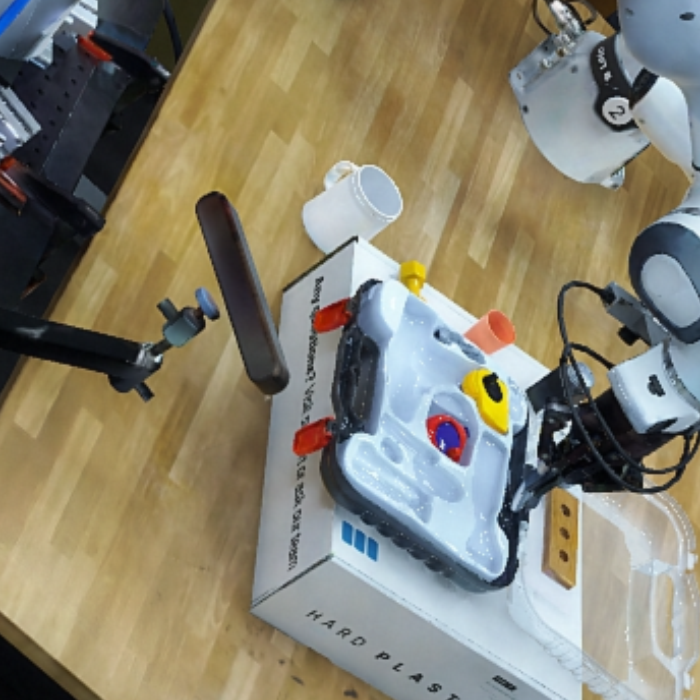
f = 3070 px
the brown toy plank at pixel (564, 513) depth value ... 3.1 meters.
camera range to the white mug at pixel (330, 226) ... 3.2 meters.
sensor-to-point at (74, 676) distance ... 2.7 meters.
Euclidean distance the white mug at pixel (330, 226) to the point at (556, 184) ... 0.5 meters.
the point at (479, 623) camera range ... 2.9 meters.
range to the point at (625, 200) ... 3.7 meters.
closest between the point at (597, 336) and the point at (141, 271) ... The point at (141, 271).
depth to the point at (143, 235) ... 3.0 meters.
